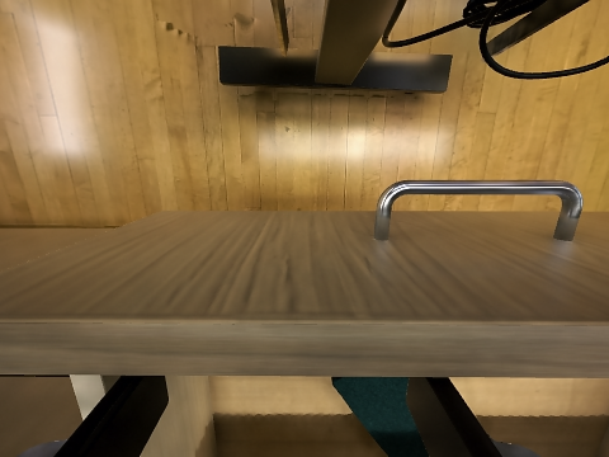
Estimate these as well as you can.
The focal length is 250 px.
**What's the z-distance of the spot at x=478, y=353 from the camera (inches)? Leave out the unit.**
2.9

**Measure how far the spot at x=478, y=353 and the spot at x=581, y=314 are from each other. Give it in inches. Leave out the unit.**
1.3

**Please report the distance between the lens and the spot at x=207, y=37. Give it in inches. Leave out the unit.**
29.2

**At what distance from the camera does the spot at x=511, y=198 appear (inches)? Leave out the unit.**
34.9

**Distance of the spot at x=581, y=314 from the lens (inches)? Leave out the unit.**
2.9

**Tell me the distance from the viewpoint to the spot at x=230, y=372. Give it in inches. Leave out the unit.**
2.9

**Which one is farther, camera-wise: the spot at x=600, y=83 or the spot at x=226, y=378?**
spot at x=600, y=83

**Not the pixel distance, the real one: how far is the spot at x=511, y=198 from the spot at x=226, y=378 (inches)? Leave out the unit.**
41.5

